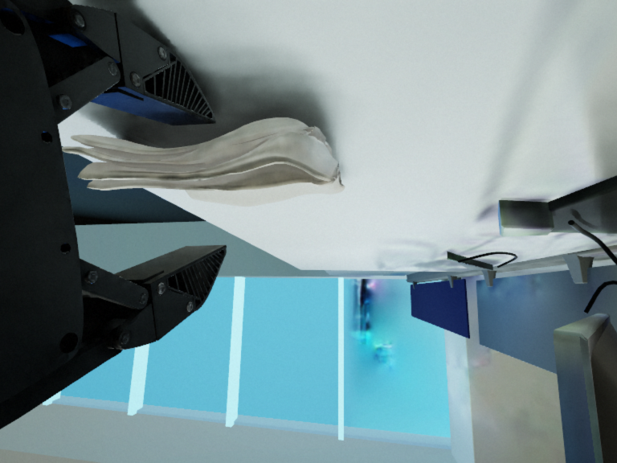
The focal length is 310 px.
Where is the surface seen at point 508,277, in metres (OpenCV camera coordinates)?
(0.782, 0.179, 1.207)

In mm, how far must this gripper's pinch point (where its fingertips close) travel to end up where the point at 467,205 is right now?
315

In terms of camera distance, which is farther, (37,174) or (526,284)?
(526,284)

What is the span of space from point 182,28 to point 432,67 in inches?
4.44

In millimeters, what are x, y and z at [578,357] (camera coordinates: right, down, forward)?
(140, 65, 161)

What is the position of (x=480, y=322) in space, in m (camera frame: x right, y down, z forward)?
(0.814, 0.428, 1.461)

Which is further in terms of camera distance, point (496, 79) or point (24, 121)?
point (496, 79)

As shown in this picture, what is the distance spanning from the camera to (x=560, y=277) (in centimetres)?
91.1

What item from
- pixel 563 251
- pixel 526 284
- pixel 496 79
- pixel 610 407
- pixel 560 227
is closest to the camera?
pixel 496 79

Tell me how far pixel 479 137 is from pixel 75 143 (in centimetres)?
29.3

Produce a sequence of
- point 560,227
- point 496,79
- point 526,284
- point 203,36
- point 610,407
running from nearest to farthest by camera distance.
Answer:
point 203,36 < point 496,79 < point 610,407 < point 560,227 < point 526,284

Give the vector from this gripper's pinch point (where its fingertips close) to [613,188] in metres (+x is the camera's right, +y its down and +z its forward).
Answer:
(0.337, -0.017, 0.084)

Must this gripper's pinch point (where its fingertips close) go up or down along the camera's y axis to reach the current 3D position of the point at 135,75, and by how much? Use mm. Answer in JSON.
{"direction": "up", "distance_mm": 34}

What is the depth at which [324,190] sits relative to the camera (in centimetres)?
27.7

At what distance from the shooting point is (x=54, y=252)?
2.72 inches

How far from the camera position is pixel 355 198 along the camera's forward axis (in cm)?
36.3

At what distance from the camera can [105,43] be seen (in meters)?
0.102

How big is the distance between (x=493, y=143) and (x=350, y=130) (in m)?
0.105

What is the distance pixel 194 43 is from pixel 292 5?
0.156 feet

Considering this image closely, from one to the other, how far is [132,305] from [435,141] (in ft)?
0.684

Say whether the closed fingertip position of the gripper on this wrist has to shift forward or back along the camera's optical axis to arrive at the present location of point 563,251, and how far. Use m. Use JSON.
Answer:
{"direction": "forward", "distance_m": 0.561}

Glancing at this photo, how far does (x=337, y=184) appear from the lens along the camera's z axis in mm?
259

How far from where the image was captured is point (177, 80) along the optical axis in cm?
14.1

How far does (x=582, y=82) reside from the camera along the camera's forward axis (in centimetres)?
15.6

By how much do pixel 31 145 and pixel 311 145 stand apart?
0.403 feet

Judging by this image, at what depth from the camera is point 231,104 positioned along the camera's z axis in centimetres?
18.2

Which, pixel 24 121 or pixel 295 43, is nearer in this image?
pixel 24 121
